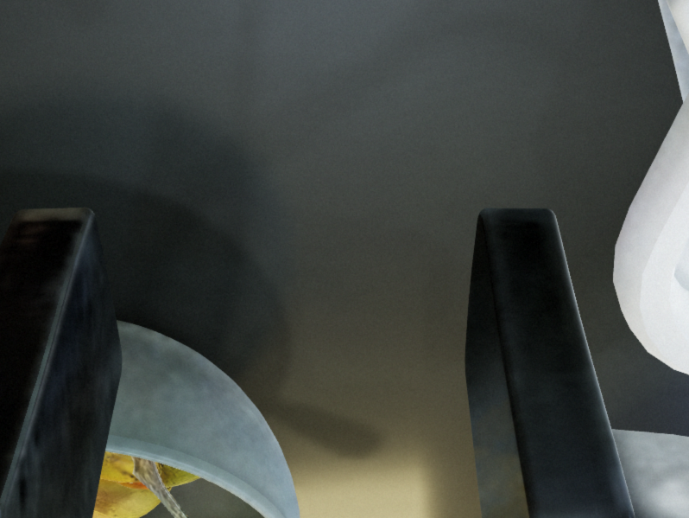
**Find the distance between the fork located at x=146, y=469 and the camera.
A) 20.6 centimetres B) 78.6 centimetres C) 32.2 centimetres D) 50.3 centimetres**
C

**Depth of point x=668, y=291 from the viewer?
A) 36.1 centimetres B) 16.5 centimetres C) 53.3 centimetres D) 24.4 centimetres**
B

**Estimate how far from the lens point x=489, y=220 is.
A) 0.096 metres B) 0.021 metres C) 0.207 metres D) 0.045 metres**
A

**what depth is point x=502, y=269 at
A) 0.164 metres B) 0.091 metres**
B

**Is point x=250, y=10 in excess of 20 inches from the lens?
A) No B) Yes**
A

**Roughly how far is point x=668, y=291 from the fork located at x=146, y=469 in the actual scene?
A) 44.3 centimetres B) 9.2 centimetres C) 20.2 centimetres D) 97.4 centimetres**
C

